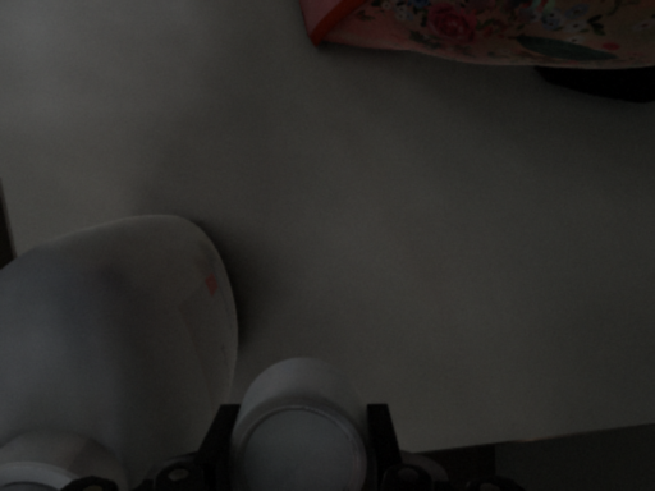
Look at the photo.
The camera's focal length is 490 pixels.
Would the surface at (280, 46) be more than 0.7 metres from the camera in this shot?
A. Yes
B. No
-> B.
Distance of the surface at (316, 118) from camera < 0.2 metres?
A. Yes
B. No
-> B.
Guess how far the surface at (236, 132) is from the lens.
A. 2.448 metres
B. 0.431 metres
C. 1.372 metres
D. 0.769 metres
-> B.
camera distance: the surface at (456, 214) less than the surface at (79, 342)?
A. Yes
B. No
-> B.
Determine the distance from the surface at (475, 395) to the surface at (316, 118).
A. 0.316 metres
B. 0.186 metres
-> A.
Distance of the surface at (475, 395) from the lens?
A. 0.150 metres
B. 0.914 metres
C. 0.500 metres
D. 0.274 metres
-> C.
